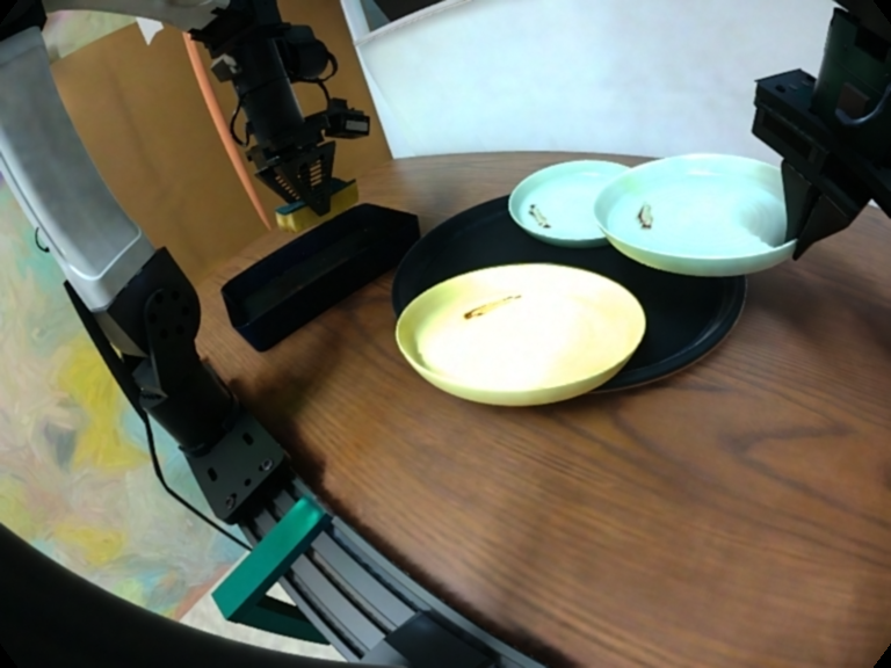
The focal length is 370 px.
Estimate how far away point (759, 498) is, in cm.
15.0
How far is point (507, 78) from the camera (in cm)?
64.8
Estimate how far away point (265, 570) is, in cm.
17.1
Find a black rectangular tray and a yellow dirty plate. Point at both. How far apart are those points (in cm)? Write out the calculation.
Black rectangular tray: at (348, 264), depth ≈ 41.2 cm
Yellow dirty plate: at (558, 314), depth ≈ 29.8 cm
Gap across the image ≈ 21.3 cm
Depth gap = 41.2 - 29.8 = 11.4 cm
Straight-line distance = √(gap across the image² + depth gap²) = √(21.3² + 11.4²) = 24.2 cm
